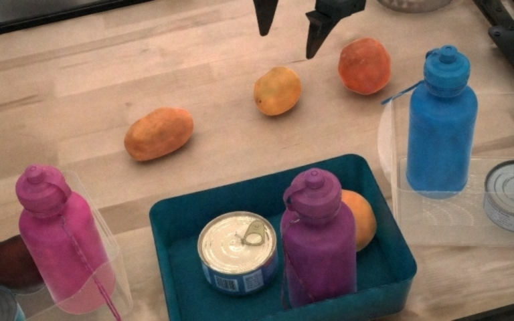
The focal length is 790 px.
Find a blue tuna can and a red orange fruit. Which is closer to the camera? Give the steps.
Blue tuna can: at (233, 255), depth ~ 85.0 cm
Red orange fruit: at (361, 59), depth ~ 102.9 cm
Comparison: 85.0 < 102.9
Closer: blue tuna can
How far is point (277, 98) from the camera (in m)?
1.03
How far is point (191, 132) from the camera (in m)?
1.02
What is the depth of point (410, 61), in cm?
111.1
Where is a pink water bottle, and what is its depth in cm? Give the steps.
Location: (66, 249)
Endpoints: (27, 247), (92, 214)
Size in pixels = sqrt((92 - 27)**2 + (247 - 214)**2) = 73 px
Real size ~ 7.1 cm
Depth = focal length * real size / size in pixels = 790 * 7.1 / 73 = 76.8 cm
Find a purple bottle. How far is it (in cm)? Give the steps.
Location: (323, 266)
Endpoints: (282, 244), (355, 243)
Size in pixels = sqrt((355 - 282)**2 + (244 - 243)**2) = 73 px
Real size ~ 7.0 cm
Depth = focal length * real size / size in pixels = 790 * 7.0 / 73 = 75.8 cm
